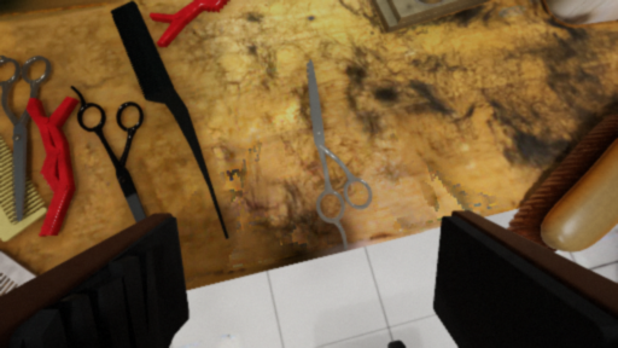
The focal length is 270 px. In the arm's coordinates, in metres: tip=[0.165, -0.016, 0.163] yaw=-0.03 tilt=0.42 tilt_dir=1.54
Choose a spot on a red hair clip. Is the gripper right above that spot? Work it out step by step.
Red hair clip: at (65, 185)
Where the gripper would land: (309, 244)
Gap right in the picture: about -0.187 m
Gap up in the picture: about 0.046 m
Picture right, in the arm's axes = (cos(yaw), sin(yaw)) = (cos(-0.03), sin(-0.03)) = (1.000, -0.030)
Picture up, in the arm's axes = (-sin(yaw), cos(yaw)) = (0.030, 1.000)
Move = gap right * picture right + gap up * picture up = -0.187 * (1.000, -0.030) + 0.046 * (0.030, 1.000) = (-0.186, 0.052) m
Goal = tip + move = (0.165, -0.016) + (-0.186, 0.052) = (-0.021, 0.036) m
Length of the move = sqrt((-0.186)^2 + 0.052^2) = 0.193 m
Lined up (within 0.02 m)? 0.193 >= 0.02, so no
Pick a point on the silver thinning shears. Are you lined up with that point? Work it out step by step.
Silver thinning shears: at (315, 103)
Where the gripper would land: (309, 244)
Gap right in the picture: about 0.007 m
Gap up in the picture: about 0.117 m
Picture right, in the arm's axes = (cos(yaw), sin(yaw)) = (cos(-0.03), sin(-0.03)) = (1.000, -0.030)
Picture up, in the arm's axes = (-sin(yaw), cos(yaw)) = (0.030, 1.000)
Move = gap right * picture right + gap up * picture up = 0.007 * (1.000, -0.030) + 0.117 * (0.030, 1.000) = (0.011, 0.117) m
Goal = tip + move = (0.165, -0.016) + (0.011, 0.117) = (0.176, 0.101) m
Length of the move = sqrt(0.011^2 + 0.117^2) = 0.118 m
Lined up (within 0.02 m)? 0.118 >= 0.02, so no
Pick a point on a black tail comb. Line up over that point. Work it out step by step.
Black tail comb: at (157, 73)
Where the gripper would land: (309, 244)
Gap right in the picture: about -0.131 m
Gap up in the picture: about 0.147 m
Picture right, in the arm's axes = (cos(yaw), sin(yaw)) = (cos(-0.03), sin(-0.03)) = (1.000, -0.030)
Picture up, in the arm's axes = (-sin(yaw), cos(yaw)) = (0.030, 1.000)
Move = gap right * picture right + gap up * picture up = -0.131 * (1.000, -0.030) + 0.147 * (0.030, 1.000) = (-0.127, 0.151) m
Goal = tip + move = (0.165, -0.016) + (-0.127, 0.151) = (0.038, 0.135) m
Length of the move = sqrt((-0.127)^2 + 0.151^2) = 0.197 m
Lined up to begin with (within 0.02 m)? 0.197 >= 0.02, so no
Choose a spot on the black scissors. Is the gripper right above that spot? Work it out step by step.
Black scissors: at (118, 166)
Where the gripper would land: (309, 244)
Gap right in the picture: about -0.152 m
Gap up in the picture: about 0.062 m
Picture right, in the arm's axes = (cos(yaw), sin(yaw)) = (cos(-0.03), sin(-0.03)) = (1.000, -0.030)
Picture up, in the arm's axes = (-sin(yaw), cos(yaw)) = (0.030, 1.000)
Move = gap right * picture right + gap up * picture up = -0.152 * (1.000, -0.030) + 0.062 * (0.030, 1.000) = (-0.150, 0.067) m
Goal = tip + move = (0.165, -0.016) + (-0.150, 0.067) = (0.015, 0.051) m
Length of the move = sqrt((-0.150)^2 + 0.067^2) = 0.164 m
Lined up (within 0.02 m)? 0.164 >= 0.02, so no
